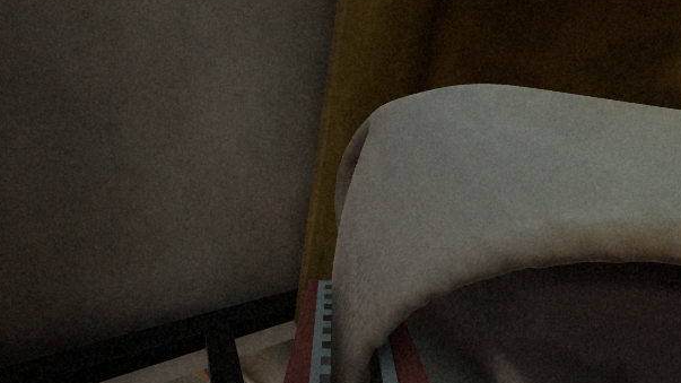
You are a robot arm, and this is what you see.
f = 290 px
[request] depth of the surface at [150, 36]
Use cm. Tell me briefly.
[reply] That's 18.6 centimetres.
[request] Tell me how far into the scene the surface at [308, 44] sits, measured from the camera. Use cm. Tell me briefly.
[reply] Its depth is about 23.7 centimetres.
[request] The surface at [269, 289] or the surface at [312, 218]: which one is nearer the camera? Tell me briefly.
[reply] It looks like the surface at [312, 218] is nearer.
[request] I'm wondering how far the surface at [312, 218] is from the surface at [269, 289]. Use cm. Tell me briefly.
[reply] About 13.2 centimetres.
